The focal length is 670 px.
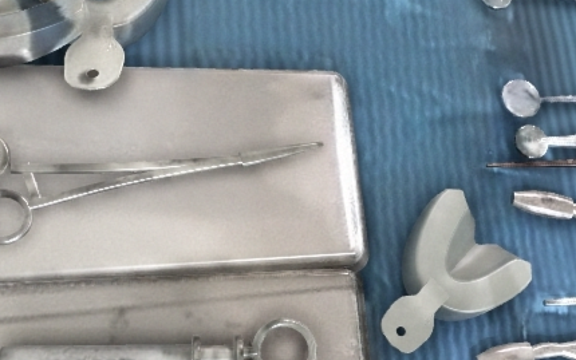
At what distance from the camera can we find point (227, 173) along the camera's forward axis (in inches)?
12.71

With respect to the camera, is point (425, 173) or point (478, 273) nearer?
point (478, 273)

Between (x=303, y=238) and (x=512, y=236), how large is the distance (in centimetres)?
11.8

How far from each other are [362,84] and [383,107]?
0.056ft

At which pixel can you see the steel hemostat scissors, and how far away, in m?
(164, 167), 0.315 m

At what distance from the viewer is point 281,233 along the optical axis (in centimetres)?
31.8

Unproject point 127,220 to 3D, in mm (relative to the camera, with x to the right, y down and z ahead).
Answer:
(-71, 18, 308)

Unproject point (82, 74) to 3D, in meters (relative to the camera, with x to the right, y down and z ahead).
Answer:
(-0.092, -0.048, 0.316)

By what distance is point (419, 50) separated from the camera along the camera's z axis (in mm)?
378

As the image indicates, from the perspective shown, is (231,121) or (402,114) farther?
(402,114)

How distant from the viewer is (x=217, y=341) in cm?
30.0

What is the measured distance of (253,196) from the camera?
0.322 metres

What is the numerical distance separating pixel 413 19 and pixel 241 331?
201 millimetres

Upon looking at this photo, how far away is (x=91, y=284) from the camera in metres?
0.298

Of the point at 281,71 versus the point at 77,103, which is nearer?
the point at 77,103

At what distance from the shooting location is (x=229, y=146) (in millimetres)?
327

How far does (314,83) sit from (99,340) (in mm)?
159

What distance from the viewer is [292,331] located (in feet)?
1.008

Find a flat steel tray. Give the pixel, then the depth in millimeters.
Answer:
(280, 110), 338 millimeters
